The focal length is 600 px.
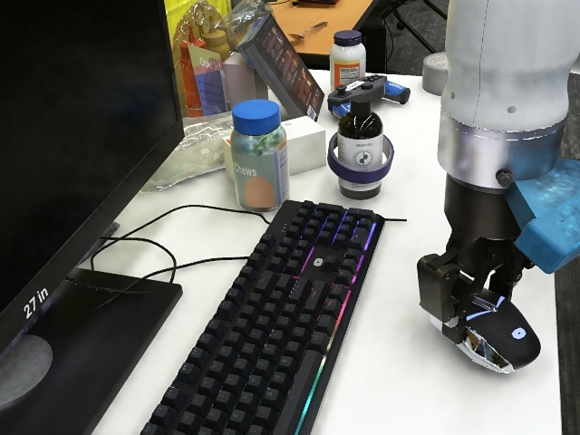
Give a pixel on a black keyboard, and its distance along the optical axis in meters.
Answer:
[274,372], 0.539 meters

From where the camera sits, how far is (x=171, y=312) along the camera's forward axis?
64.3cm

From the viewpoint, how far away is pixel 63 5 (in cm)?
48.1

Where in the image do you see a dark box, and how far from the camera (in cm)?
(275, 72), 93.3 cm

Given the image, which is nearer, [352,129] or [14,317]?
[14,317]

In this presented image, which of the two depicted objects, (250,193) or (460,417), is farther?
(250,193)

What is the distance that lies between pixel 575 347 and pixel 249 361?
4.138ft

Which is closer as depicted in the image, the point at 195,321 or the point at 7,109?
the point at 7,109

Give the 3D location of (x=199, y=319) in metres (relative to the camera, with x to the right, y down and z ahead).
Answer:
(-0.095, 0.107, 0.632)

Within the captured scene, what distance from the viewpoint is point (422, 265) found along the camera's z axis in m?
0.48

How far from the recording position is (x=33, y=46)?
0.45m

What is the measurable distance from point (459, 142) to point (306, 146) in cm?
43.7

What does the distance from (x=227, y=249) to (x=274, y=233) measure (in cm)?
6.3

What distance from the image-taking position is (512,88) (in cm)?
39.4

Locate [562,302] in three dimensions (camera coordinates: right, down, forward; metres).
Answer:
(0.757, 0.236, 1.670)

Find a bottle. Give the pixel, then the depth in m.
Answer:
(352, 150), 0.763 m

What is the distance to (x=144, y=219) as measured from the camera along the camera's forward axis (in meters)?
0.80

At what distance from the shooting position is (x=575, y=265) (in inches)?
70.79

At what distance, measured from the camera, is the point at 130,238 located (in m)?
0.74

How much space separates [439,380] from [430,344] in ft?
0.14
